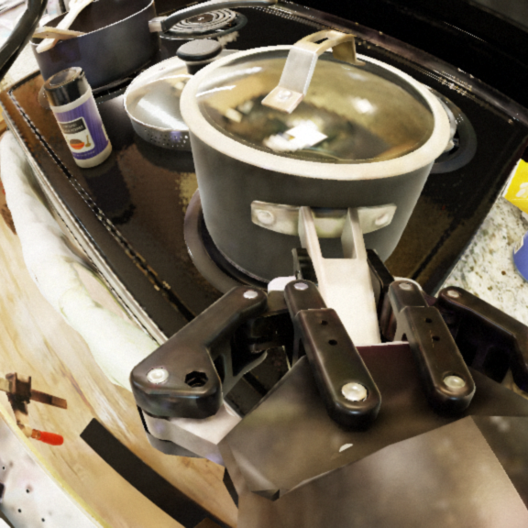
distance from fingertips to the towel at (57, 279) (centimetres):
31.8
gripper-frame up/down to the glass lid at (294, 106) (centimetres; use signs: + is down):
-7.6
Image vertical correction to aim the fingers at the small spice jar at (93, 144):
up
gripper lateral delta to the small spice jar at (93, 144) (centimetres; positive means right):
-22.1
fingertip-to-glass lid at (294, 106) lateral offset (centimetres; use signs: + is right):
-1.7
